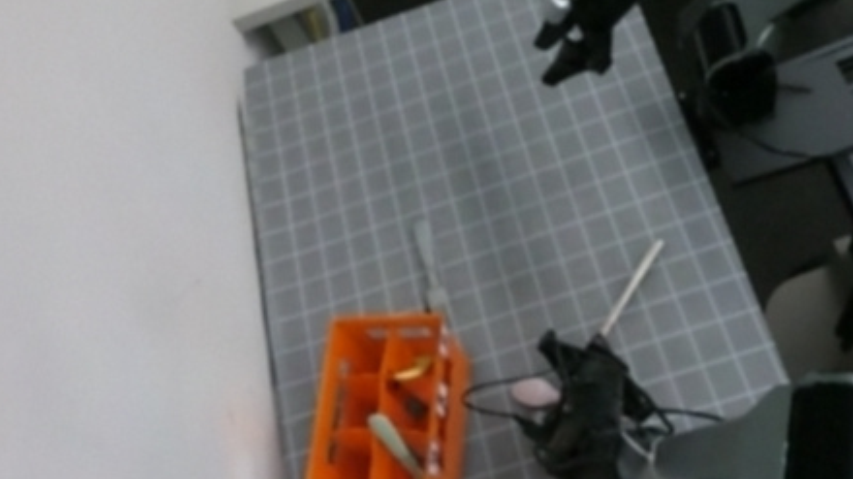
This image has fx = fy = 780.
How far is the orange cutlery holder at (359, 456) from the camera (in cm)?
91.3
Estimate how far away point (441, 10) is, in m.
1.207
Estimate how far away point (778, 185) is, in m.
1.832
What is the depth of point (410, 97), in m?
1.152
